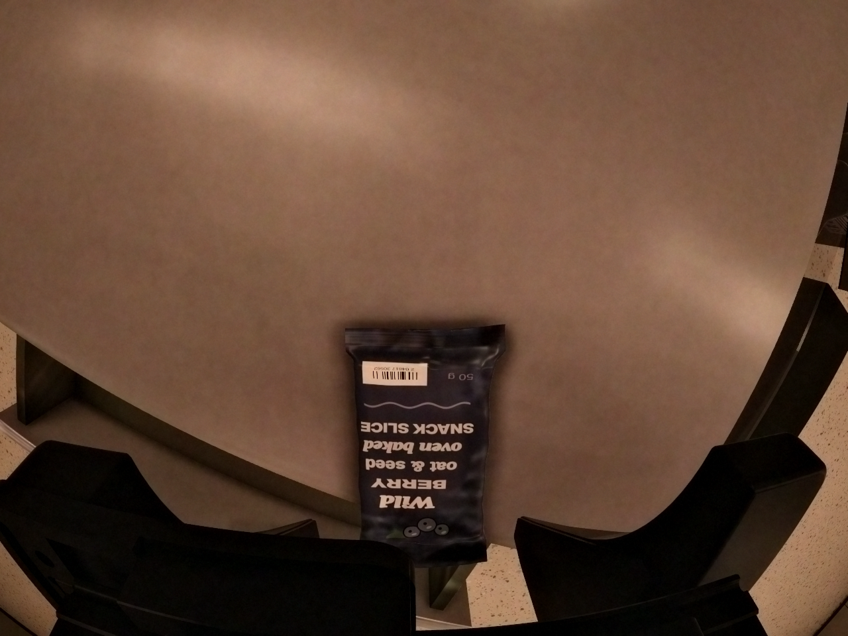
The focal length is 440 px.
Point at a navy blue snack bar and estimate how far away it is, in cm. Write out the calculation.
Position in the image: (413, 466)
Endpoints: (358, 449), (488, 445)
Span in the image = √((488 − 358)² + (449 − 445)²) = 130 px
True span ≈ 5.9 cm
Depth = focal length × true span ÷ span in the image = 440 × 5.9 ÷ 130 = 20.0 cm
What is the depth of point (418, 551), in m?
0.21
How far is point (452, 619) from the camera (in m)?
0.40
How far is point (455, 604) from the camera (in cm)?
42.1
